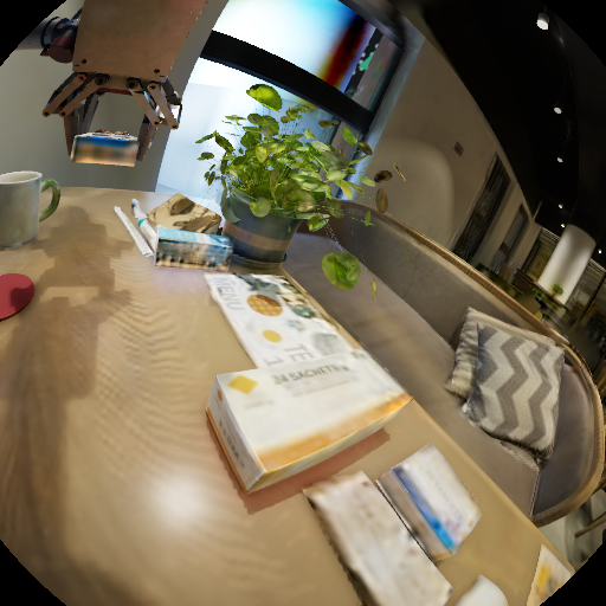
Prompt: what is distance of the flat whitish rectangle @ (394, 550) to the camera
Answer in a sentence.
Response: It's about 0.129 m away.

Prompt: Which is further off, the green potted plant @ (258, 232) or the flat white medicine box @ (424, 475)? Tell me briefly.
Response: Farther: the green potted plant

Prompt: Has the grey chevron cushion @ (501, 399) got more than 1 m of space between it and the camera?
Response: nope

